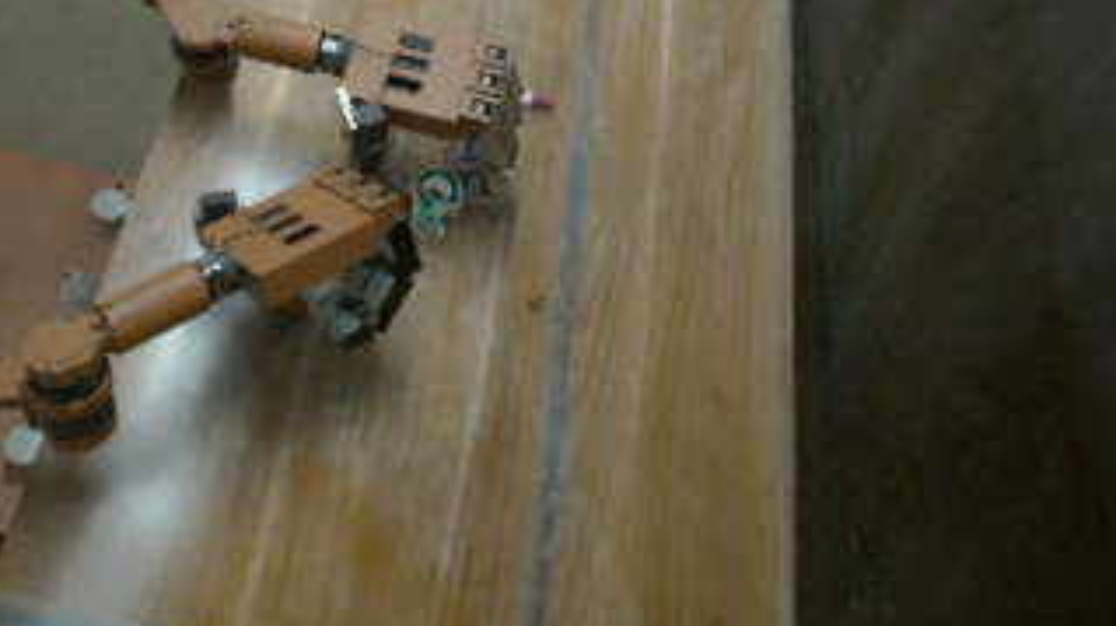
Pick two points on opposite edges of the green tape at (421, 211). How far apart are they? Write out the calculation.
Real span ≈ 8.5 cm
Opposite edges: (439, 167), (439, 241)
Span in the image = 241 − 167 = 74 px
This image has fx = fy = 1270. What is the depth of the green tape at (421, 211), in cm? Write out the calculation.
Depth = focal length × real span / span in the image = 1270 × 8.5 / 74 = 145.9 cm
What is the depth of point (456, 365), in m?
1.309
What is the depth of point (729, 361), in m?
1.380
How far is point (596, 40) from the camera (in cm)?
160.7
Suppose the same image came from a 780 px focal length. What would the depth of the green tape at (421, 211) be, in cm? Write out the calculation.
Depth = focal length × real span / span in the image = 780 × 8.5 / 74 = 89.6 cm
